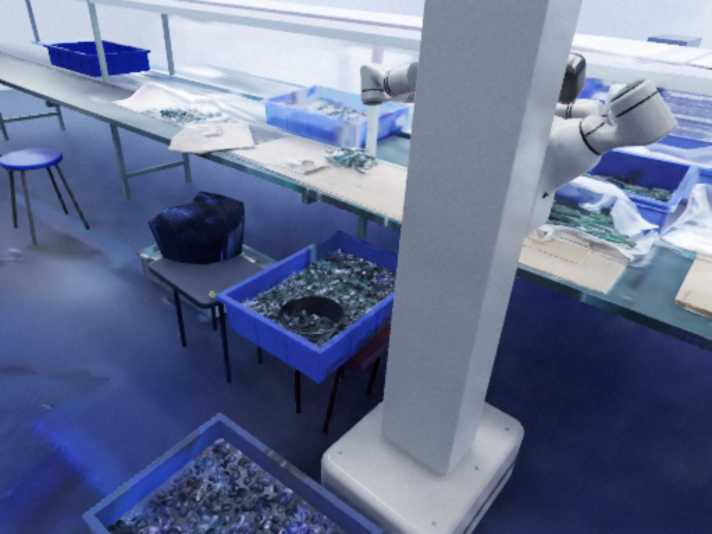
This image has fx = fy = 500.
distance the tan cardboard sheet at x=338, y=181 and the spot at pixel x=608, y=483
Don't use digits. one hundred thirty-nine centimetres
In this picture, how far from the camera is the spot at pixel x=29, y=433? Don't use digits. one hundred seventy-five centimetres
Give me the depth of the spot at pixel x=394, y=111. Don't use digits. two hundred twenty-eight centimetres
